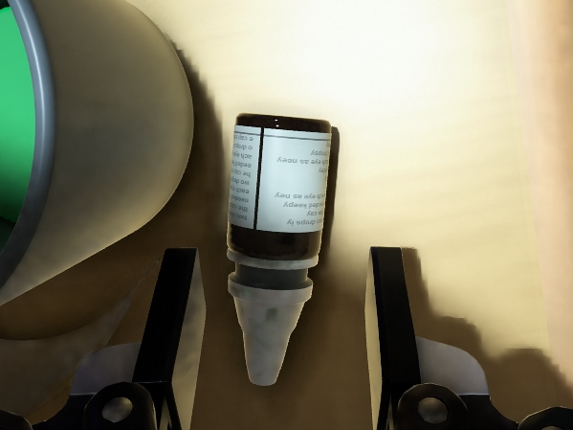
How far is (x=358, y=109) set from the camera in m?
0.19

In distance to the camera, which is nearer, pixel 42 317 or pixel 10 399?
pixel 10 399

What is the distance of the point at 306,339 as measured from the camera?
19.8 centimetres

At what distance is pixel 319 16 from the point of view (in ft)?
0.61

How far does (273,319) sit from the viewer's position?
177 millimetres

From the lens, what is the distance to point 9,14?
0.18 meters

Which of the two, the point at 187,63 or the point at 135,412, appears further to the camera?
the point at 187,63

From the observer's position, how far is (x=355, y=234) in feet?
0.63

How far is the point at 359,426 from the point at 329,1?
4.83 inches

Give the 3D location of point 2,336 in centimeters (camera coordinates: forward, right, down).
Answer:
(21.7, -9.1, 3.9)

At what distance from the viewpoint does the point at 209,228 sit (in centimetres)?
20.0

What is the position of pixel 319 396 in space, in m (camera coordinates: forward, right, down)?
(0.200, 0.010, 0.054)

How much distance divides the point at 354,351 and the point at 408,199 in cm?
4.7

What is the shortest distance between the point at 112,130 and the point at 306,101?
0.07 metres

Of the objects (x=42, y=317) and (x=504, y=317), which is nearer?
(x=504, y=317)

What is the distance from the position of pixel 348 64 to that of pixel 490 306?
78mm

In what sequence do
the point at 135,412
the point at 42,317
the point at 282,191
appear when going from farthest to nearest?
1. the point at 42,317
2. the point at 282,191
3. the point at 135,412

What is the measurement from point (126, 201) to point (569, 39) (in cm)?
12.2

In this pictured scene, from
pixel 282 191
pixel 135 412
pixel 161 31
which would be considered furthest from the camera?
pixel 161 31

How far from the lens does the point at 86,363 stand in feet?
0.41

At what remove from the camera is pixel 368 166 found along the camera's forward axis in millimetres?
188

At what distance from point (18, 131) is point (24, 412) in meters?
0.07

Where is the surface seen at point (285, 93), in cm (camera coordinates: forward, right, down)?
(19.0, 0.0, -3.4)
